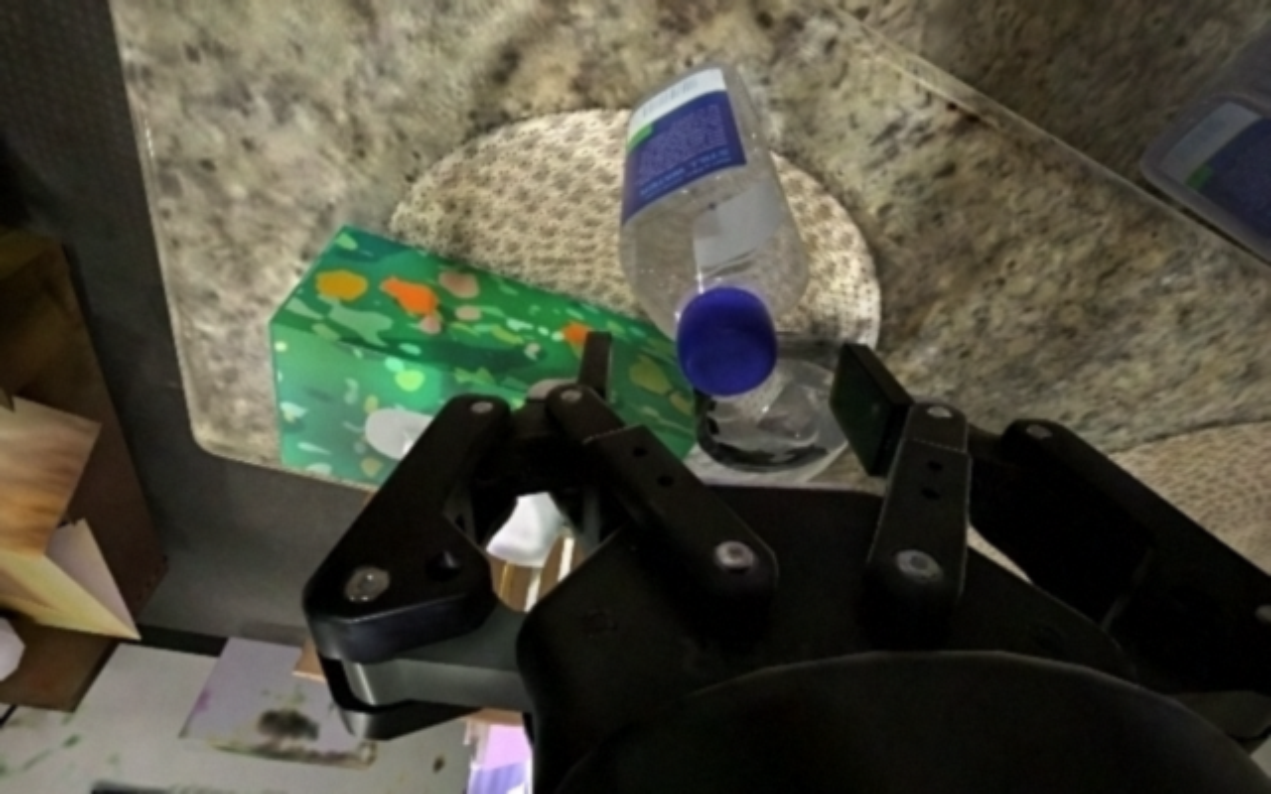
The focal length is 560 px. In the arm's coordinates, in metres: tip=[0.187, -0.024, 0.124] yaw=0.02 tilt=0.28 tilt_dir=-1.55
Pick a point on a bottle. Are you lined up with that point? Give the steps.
Bottle: at (707, 217)
Spot straight below the gripper: (692, 144)
Error right in the picture: about -0.005 m, ignoring height (the point only appears right of the landing spot because of the viewpoint)
Error up in the picture: about 0.028 m, ignoring height (the point only appears below the landing spot because of the viewpoint)
Picture right, in the arm's axes = (cos(yaw), sin(yaw)) = (cos(0.02), sin(0.02)) = (1.000, 0.020)
Picture up, in the arm's axes = (-sin(yaw), cos(yaw)) = (-0.020, 1.000)
Move = error right * picture right + error up * picture up = -0.005 * (1.000, 0.020) + 0.028 * (-0.020, 1.000) = (-0.006, 0.028) m
Goal = tip + move = (0.187, -0.024) + (-0.006, 0.028) = (0.181, 0.004) m
Distance to move = sqrt((-0.006)^2 + 0.028^2) = 0.029 m
Lined up (within 0.02 m)? 0.029 >= 0.02, so no
